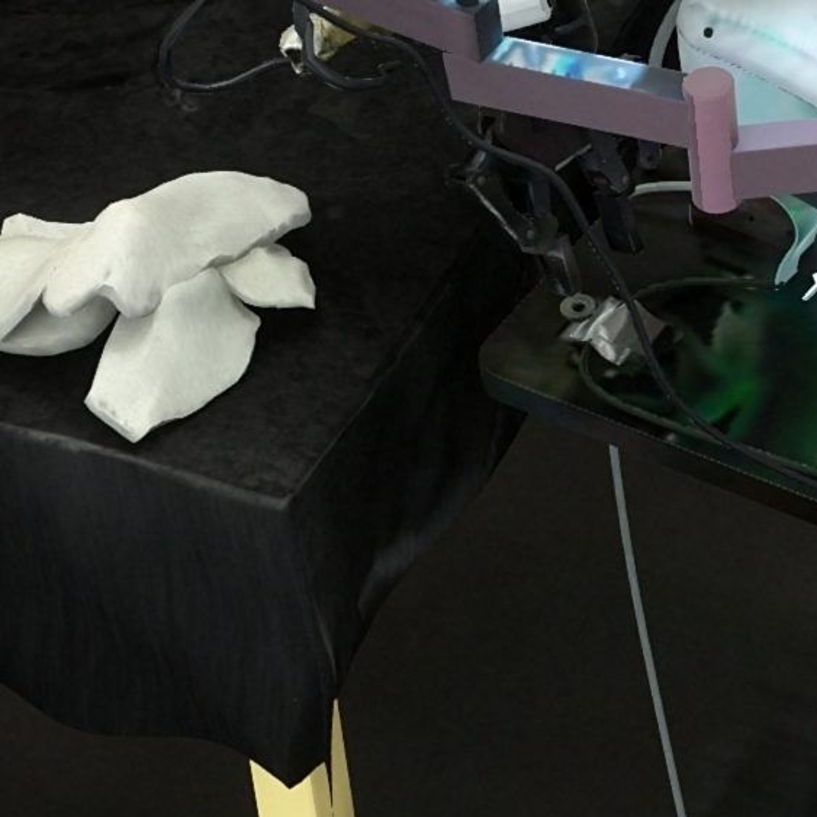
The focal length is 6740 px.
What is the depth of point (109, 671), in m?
3.659
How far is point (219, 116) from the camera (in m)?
3.751
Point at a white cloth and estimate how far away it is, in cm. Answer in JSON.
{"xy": [170, 266], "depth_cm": 356.6}
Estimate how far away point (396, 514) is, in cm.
365.0
